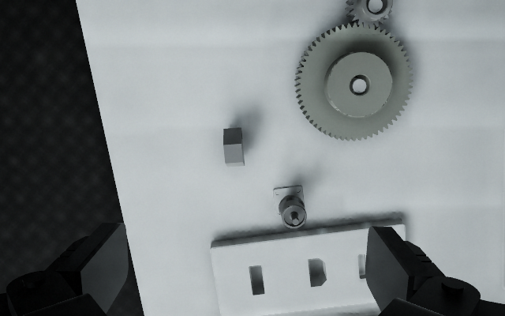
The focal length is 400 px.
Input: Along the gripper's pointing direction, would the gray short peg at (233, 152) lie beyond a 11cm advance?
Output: no
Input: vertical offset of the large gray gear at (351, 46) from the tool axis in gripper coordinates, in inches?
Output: 2.9in up
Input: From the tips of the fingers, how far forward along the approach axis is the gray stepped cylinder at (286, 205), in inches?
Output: 2.6in
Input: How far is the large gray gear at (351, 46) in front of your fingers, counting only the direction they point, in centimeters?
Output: 8.1cm
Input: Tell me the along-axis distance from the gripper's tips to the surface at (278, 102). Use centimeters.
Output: 9.1cm
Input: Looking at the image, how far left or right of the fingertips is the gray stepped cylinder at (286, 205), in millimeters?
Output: 20mm right
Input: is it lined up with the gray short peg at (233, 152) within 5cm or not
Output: yes
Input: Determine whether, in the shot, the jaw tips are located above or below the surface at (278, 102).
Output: below
